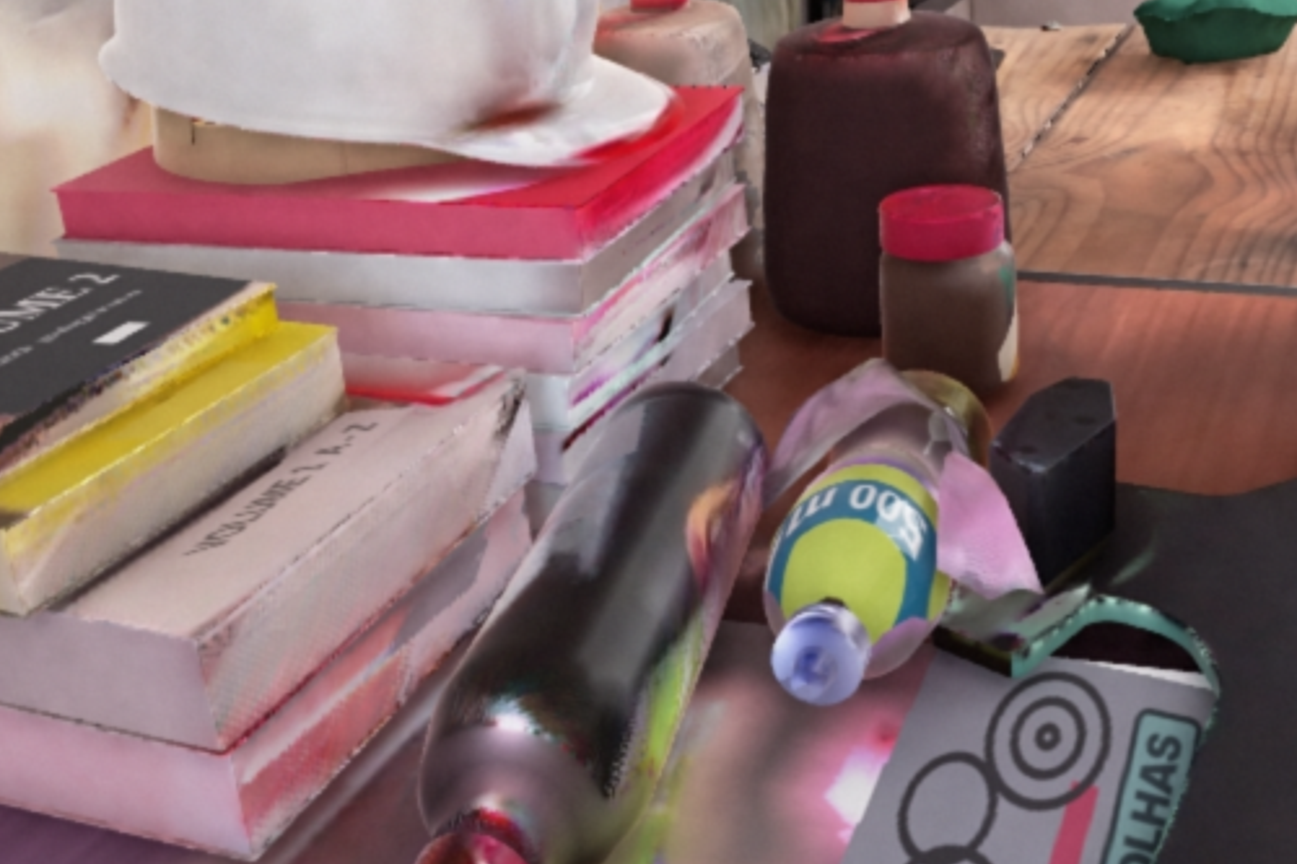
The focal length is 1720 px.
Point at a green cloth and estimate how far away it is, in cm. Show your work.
Pixel: (1202, 22)
Opposite edges: (1141, 25), (1294, 25)
Apparent span = 1294 - 1141 = 153 px
Actual span ≈ 14.3 cm
Distance = focal length * actual span / apparent span = 1720 * 14.3 / 153 = 160.8 cm
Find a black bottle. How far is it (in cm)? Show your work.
Pixel: (629, 566)
Opposite edges: (511, 581), (697, 676)
Apparent span = sqrt((697 - 511)^2 + (676 - 581)^2) = 209 px
Actual span ≈ 6.9 cm
Distance = focal length * actual span / apparent span = 1720 * 6.9 / 209 = 56.8 cm
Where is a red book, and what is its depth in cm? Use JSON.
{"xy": [491, 193], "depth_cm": 71.9}
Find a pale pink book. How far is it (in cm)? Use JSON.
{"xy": [198, 631], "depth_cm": 51.2}
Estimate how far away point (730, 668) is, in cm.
60.5
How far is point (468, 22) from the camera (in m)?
0.73
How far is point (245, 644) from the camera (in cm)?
53.3
